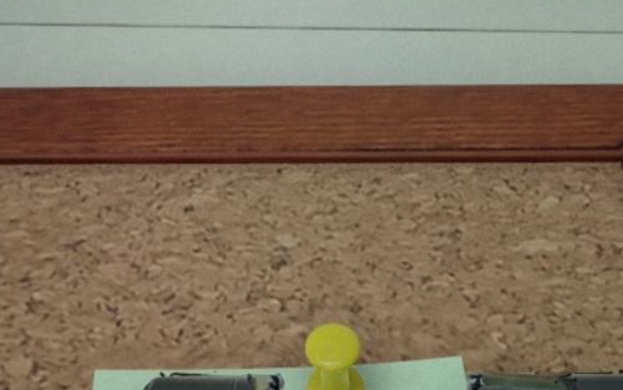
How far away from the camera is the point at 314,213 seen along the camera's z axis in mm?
146

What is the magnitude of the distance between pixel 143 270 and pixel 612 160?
81mm

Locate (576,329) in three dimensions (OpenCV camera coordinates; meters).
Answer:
(0.038, 0.020, 0.130)

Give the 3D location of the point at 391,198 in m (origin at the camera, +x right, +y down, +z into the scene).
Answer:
(0.013, 0.001, 0.148)

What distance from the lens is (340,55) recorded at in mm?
198

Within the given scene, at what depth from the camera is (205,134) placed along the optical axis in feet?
0.510

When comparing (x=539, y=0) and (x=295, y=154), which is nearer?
(x=295, y=154)

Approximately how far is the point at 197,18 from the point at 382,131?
72 millimetres

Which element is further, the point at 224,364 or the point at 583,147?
the point at 583,147

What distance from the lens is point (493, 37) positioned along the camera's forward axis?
0.663 ft

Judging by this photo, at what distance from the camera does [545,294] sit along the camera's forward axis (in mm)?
134

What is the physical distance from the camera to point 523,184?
0.492 ft

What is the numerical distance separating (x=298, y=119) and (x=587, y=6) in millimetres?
91

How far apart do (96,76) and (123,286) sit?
7.2 cm

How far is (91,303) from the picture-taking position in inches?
5.25

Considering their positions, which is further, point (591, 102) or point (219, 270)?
point (591, 102)

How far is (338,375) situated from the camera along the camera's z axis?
116 mm
